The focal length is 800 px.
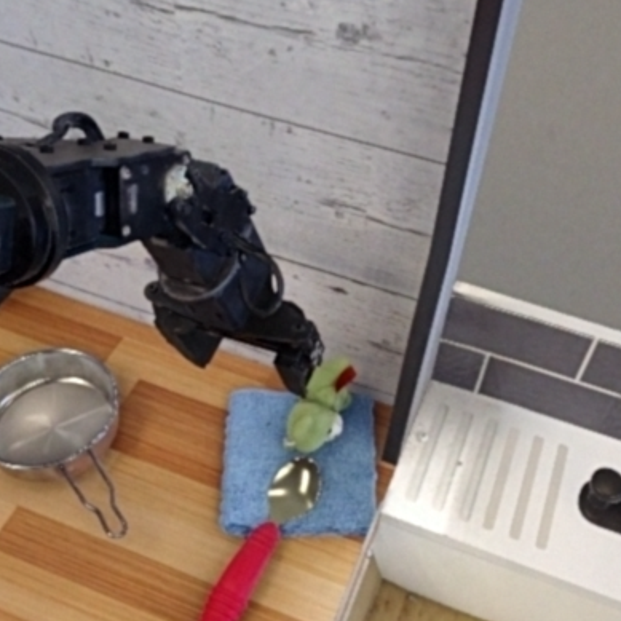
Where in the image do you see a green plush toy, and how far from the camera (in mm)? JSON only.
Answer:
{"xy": [312, 430], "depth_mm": 522}

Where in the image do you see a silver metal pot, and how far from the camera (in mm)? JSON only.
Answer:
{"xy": [8, 423], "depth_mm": 571}

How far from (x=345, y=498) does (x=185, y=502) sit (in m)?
0.10

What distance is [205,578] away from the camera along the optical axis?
0.50 meters

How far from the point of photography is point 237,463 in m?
0.54

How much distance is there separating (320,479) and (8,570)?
0.20 metres

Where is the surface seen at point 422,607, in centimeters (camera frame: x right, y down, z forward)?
(8.4, 22.2, 59.4)

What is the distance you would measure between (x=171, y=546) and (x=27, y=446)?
0.13 metres

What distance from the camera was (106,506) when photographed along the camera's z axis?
53.2 centimetres

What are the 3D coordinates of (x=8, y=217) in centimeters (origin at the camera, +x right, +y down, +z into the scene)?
(-9.3, -2.9, 25.4)

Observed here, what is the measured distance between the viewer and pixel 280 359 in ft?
1.39

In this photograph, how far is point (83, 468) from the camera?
1.786 ft

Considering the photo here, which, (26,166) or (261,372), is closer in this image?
(26,166)

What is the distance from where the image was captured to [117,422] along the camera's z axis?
1.858 ft

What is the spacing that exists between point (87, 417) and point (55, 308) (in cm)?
11.0

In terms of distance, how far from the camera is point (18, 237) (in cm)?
25.8

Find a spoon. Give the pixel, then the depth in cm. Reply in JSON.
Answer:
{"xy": [305, 478], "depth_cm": 53.4}

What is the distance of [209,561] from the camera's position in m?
0.51
